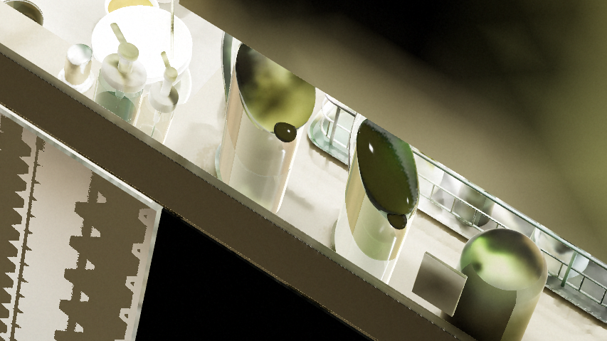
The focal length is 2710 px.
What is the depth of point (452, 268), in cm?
379.7
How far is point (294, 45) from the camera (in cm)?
367.9
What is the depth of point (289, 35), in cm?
367.0
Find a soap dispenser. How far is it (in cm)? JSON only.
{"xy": [154, 121], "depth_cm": 407.3}
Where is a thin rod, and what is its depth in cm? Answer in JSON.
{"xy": [173, 16], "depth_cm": 439.3}
